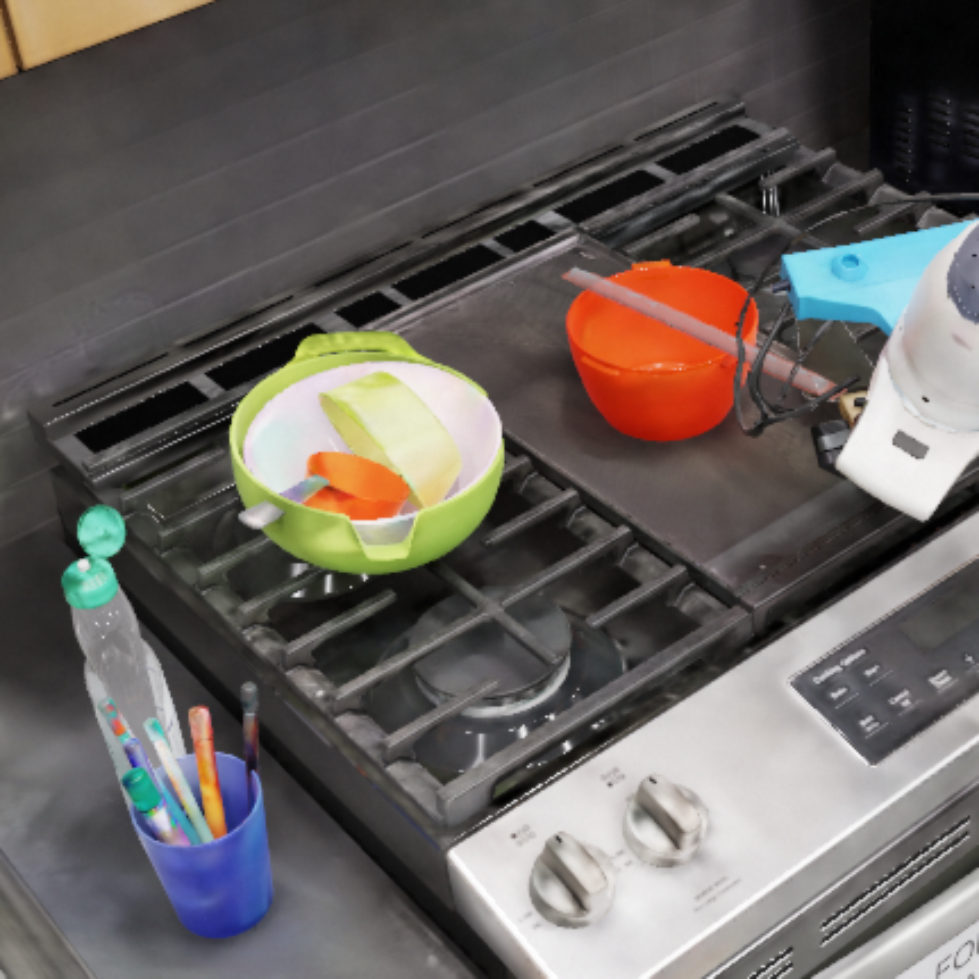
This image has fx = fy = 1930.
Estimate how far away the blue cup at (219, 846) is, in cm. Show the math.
Real span: about 7.2 cm
Edges: (159, 876), (265, 825)
Span in pixels = sqrt((265 - 159)^2 + (876 - 825)^2) = 118 px
Depth = focal length * real span / span in pixels = 1930 * 7.2 / 118 = 117.8 cm
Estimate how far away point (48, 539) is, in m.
1.563
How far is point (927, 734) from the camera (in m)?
1.230
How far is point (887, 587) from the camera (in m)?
1.305
